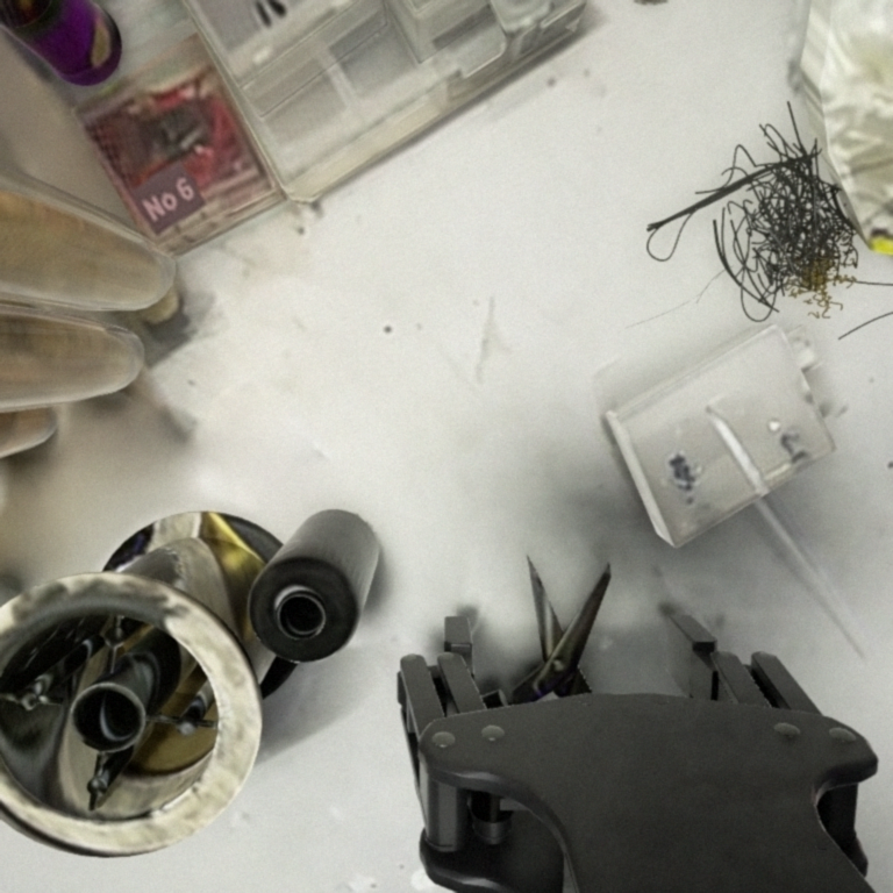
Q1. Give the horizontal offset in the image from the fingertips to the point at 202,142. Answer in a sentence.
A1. The TCP must translate sideways to align with the point at 202,142, by 11 centimeters to the left.

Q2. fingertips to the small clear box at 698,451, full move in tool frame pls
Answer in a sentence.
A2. In the end effector's frame, the offset from the fingertips to the small clear box at 698,451 is 4 centimeters to the right, 6 centimeters up and 1 centimeter forward.

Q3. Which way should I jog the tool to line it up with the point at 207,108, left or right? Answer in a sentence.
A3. To reach the point at 207,108, the hand has to go left.

